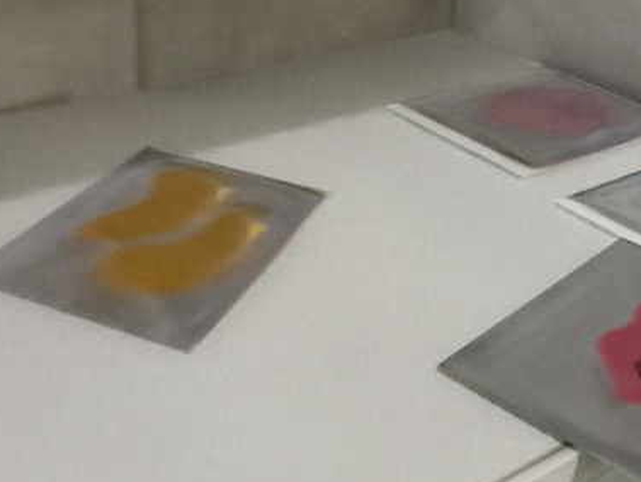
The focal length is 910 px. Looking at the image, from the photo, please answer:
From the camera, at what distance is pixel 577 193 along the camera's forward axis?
360 mm

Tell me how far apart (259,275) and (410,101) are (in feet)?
0.552

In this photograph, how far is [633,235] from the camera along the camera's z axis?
33.2 centimetres

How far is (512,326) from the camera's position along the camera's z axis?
10.90 inches

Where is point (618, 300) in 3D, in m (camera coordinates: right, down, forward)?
(0.094, 0.019, 0.291)

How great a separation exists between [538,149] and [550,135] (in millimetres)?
16

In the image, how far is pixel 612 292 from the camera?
0.296m

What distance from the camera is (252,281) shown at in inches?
11.41

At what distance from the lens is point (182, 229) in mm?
310

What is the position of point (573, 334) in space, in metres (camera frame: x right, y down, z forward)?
(0.075, 0.028, 0.273)

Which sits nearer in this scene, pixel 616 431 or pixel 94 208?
pixel 616 431

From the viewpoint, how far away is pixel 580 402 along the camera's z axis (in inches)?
9.73

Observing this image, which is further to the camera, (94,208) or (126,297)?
(94,208)

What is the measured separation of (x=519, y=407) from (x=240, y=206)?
0.422 ft

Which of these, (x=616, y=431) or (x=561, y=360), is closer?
(x=616, y=431)

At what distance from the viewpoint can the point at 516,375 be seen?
256mm

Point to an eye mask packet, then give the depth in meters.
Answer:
(198, 223), 0.314 meters

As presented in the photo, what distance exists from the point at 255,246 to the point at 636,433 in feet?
0.435
